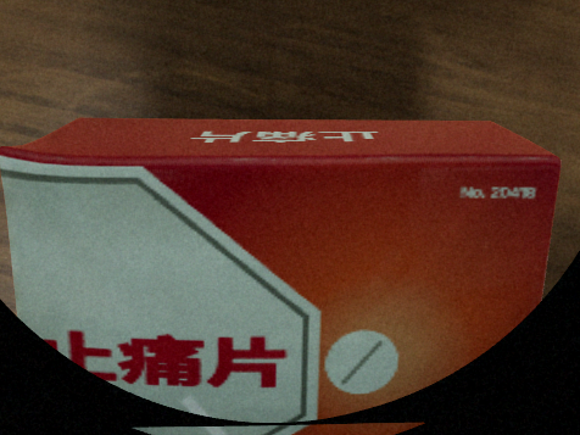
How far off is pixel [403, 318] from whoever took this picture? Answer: The range from the camera to pixel [403, 318] is 8.1 cm.
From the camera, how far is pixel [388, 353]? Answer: From the viewpoint of this photo, pixel [388, 353] is 8.2 cm away.
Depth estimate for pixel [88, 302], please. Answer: Relative to the camera, pixel [88, 302] sits at a depth of 8.1 cm.
